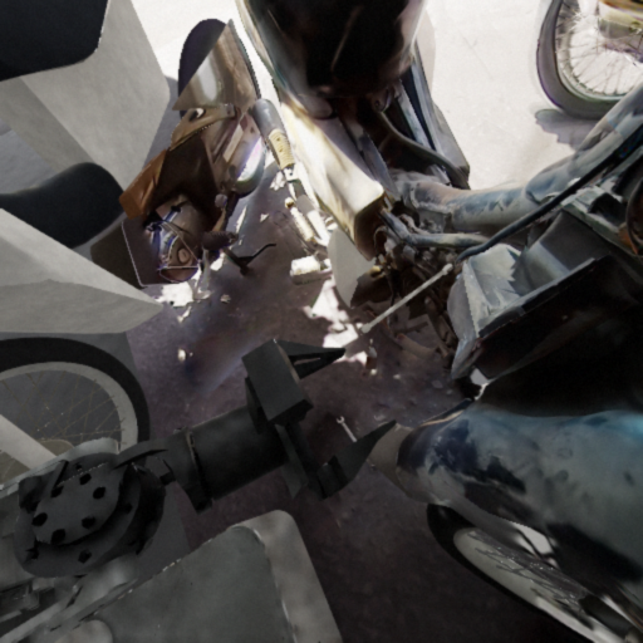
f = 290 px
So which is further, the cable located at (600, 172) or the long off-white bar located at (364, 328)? long off-white bar
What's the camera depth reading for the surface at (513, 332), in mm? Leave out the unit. 191
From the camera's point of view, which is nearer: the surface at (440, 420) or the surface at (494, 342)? surface at (494, 342)
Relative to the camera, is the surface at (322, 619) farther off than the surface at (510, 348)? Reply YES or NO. YES.
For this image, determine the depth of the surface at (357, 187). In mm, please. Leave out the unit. 469
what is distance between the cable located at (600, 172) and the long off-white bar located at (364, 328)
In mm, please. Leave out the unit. 271
